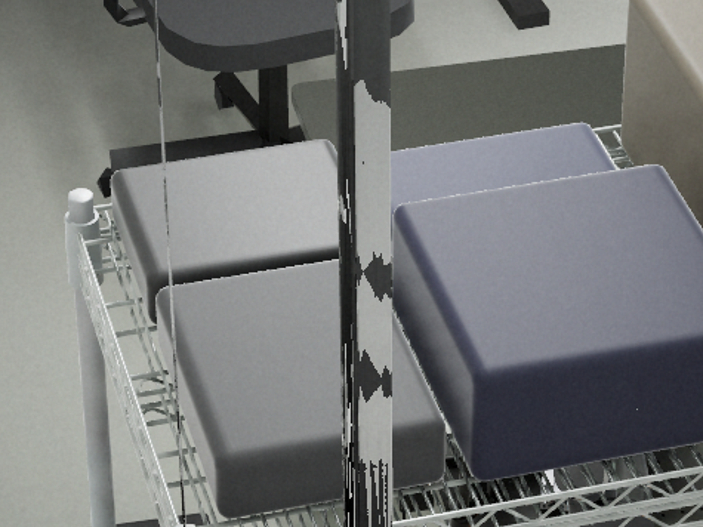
In the depth comparison of the navy bin located at (640, 307) and the point at (314, 104), the closer one is the navy bin located at (640, 307).
Measured from the camera, the closer of the point at (640, 443) and the point at (61, 425) is the point at (640, 443).
From the navy bin located at (640, 307) to the point at (535, 462) it is 16 cm.
The estimated depth of the point at (517, 310) from the camera is 257 cm.
Measured from the camera, the point at (535, 462) is 256 cm away.
The depth at the point at (546, 360) is 251 cm.
From where the picture was taken, the point at (653, 79) is about 285 cm away.
The Euclidean distance from the point at (546, 360) to the point at (653, 79) measures 44 cm.
